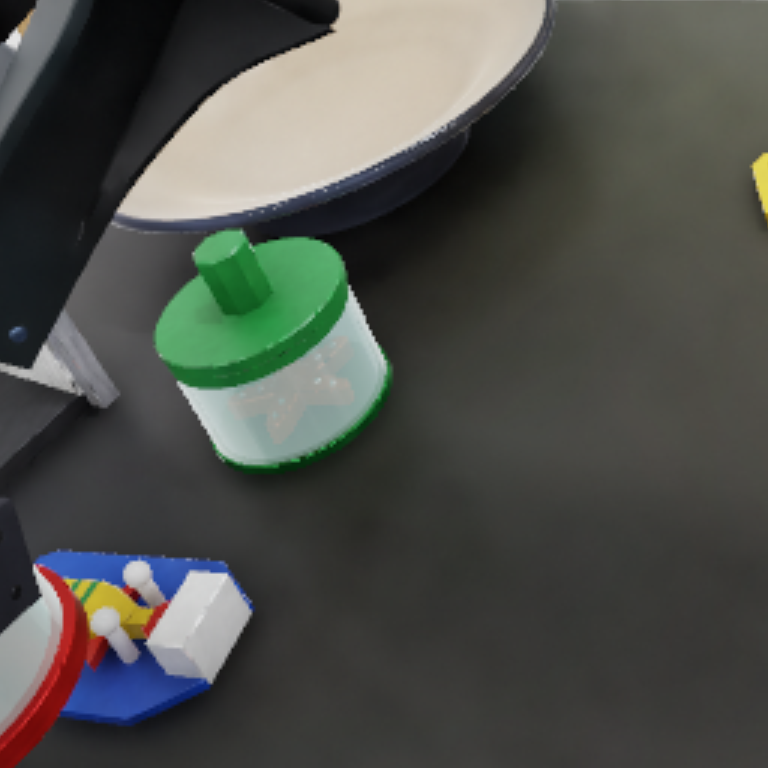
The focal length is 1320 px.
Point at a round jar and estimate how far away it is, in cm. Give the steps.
Location: (331, 373)
Edges: (210, 435), (380, 347)
Span in pixels = sqrt((380 - 210)^2 + (435 - 347)^2) = 191 px
True span ≈ 6.5 cm
Depth = focal length * true span / span in pixels = 1320 * 6.5 / 191 = 44.9 cm
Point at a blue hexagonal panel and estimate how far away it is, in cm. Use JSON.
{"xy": [193, 607], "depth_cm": 37.8}
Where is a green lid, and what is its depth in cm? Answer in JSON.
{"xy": [208, 313], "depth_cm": 44.7}
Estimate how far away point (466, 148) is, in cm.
59.2
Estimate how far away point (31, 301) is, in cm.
19.7
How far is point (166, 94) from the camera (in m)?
0.195
